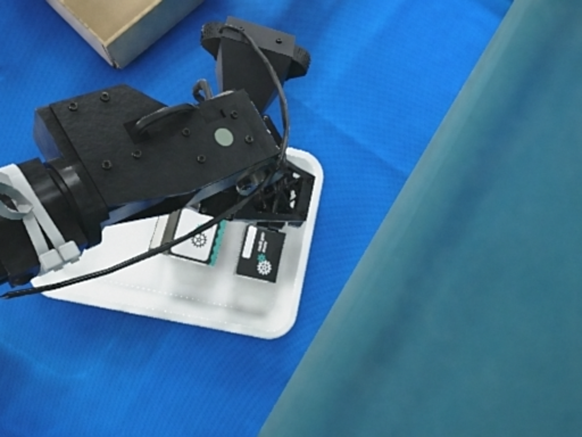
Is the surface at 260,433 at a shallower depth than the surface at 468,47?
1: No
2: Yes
2

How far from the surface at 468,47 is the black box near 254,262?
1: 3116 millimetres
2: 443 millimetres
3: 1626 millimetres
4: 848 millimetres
2

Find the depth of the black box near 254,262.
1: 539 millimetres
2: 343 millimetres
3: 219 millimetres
1

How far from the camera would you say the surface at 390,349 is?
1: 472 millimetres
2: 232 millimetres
1

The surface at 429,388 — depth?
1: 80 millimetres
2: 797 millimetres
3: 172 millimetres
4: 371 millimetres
4

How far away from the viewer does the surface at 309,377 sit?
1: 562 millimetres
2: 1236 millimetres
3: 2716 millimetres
1

